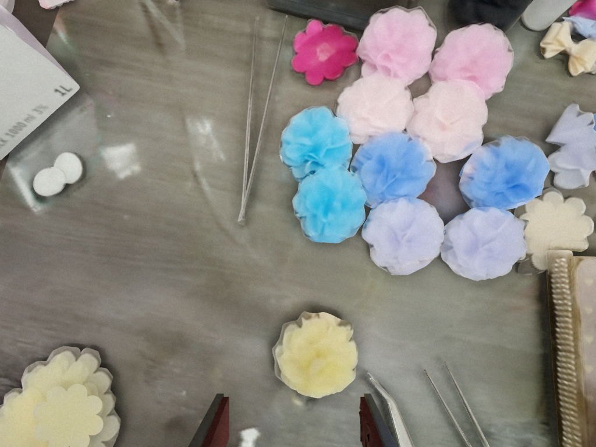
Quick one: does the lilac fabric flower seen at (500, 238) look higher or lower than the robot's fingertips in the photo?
higher
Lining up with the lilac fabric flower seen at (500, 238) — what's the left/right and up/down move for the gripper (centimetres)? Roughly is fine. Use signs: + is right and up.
[13, 9]
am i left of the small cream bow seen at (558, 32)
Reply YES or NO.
YES
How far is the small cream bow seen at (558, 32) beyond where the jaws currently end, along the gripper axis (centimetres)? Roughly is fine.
5
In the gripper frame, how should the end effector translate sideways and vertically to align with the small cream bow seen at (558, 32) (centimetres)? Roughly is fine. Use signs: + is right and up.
[18, 23]
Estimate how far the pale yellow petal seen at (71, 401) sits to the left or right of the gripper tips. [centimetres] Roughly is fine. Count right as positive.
-13
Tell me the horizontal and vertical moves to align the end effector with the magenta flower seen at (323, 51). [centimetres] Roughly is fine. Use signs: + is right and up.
[2, 22]
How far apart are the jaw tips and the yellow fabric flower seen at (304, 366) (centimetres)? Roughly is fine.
3
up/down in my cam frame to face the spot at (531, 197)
up
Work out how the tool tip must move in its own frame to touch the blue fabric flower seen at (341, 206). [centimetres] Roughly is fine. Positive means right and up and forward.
[3, 11, 3]
